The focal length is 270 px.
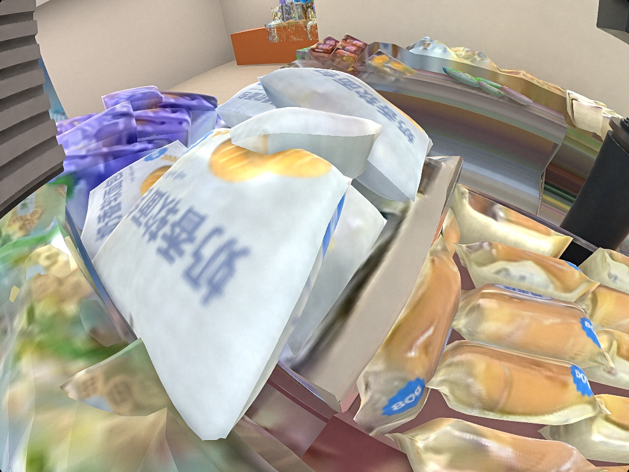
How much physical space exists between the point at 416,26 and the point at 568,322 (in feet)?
4.173

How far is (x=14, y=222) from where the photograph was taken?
0.102m

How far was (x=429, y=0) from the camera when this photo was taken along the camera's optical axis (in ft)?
2.476

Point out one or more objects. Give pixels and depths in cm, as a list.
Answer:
- purple wafer pack [123,122]: 16.9 cm
- white food packet [311,129]: 10.3 cm
- snack bag [120,372]: 5.5 cm
- wrapped cake [556,281]: 16.2 cm

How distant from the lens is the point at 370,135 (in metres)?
0.129

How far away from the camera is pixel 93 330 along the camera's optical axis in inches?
3.16

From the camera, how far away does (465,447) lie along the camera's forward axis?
0.092 m

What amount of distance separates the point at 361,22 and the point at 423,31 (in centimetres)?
30.9

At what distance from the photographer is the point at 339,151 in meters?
0.120

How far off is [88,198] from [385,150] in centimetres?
24.5

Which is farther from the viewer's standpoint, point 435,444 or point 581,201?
point 581,201

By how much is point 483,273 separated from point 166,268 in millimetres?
247

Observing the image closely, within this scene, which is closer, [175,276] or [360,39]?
[175,276]

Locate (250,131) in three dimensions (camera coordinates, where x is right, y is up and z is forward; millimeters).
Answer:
(-24, 40, 96)

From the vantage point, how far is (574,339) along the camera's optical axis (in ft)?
0.382

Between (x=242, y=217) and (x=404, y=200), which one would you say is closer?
(x=242, y=217)

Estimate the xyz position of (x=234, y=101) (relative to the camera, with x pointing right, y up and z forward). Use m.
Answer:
(-0.071, 0.119, 0.213)

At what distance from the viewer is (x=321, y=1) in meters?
1.007
